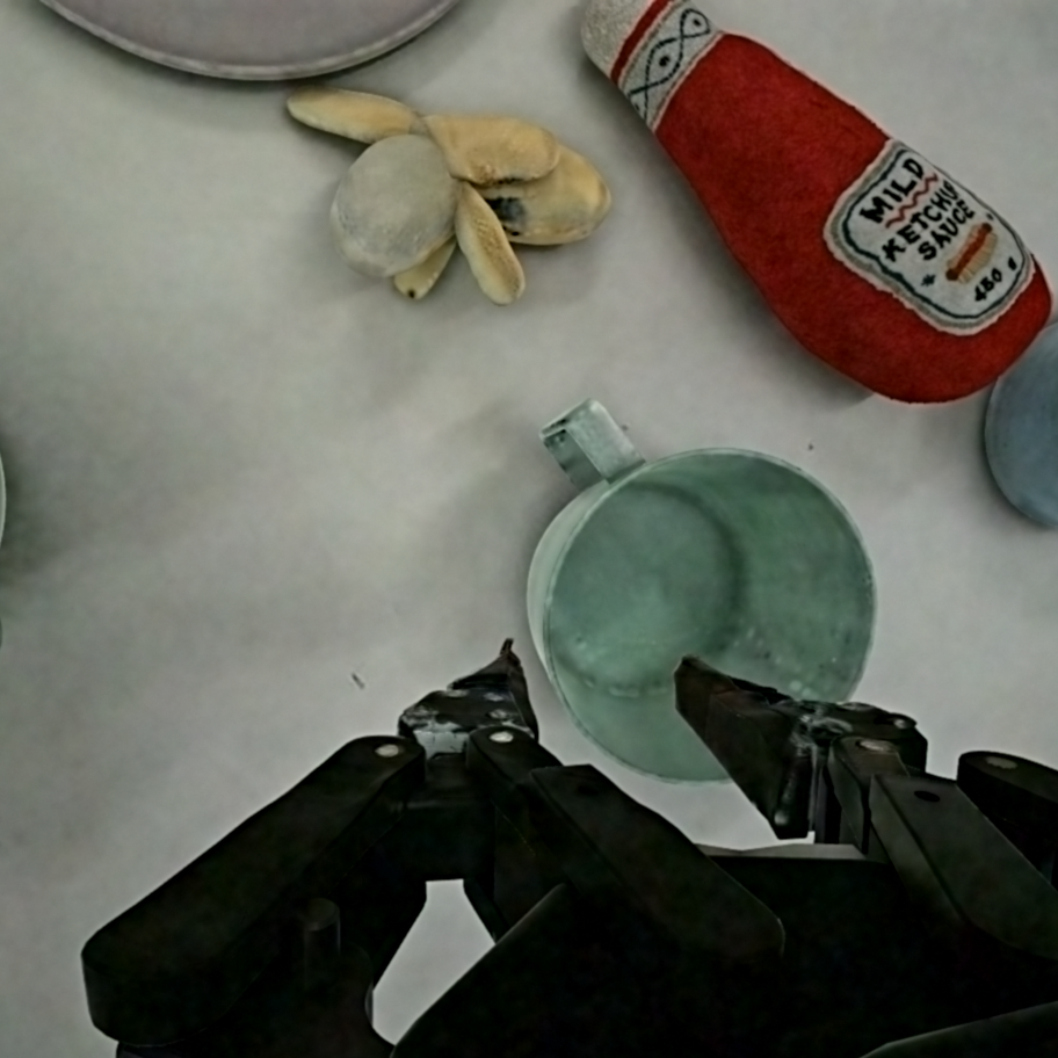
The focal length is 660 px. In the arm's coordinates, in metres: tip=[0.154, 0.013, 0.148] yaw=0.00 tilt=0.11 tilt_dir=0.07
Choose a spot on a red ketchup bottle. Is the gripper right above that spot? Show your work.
Red ketchup bottle: at (870, 274)
Going straight down, the gripper lands at: (536, 614)
Offset right in the picture: about 0.124 m
Offset up in the picture: about 0.139 m
Picture right, in the arm's axes = (cos(yaw), sin(yaw)) = (cos(0.00), sin(0.00)) = (1.000, 0.000)
Picture up, in the arm's axes = (-sin(yaw), cos(yaw)) = (0.000, 1.000)
Move = offset right * picture right + offset up * picture up = 0.124 * (1.000, 0.000) + 0.139 * (0.000, 1.000) = (0.124, 0.139) m
Target = tip + move = (0.154, 0.013) + (0.124, 0.139) = (0.278, 0.152) m
Length of the move = sqrt(0.124^2 + 0.139^2) = 0.186 m
Lined up (within 0.02 m)? 0.186 >= 0.02, so no
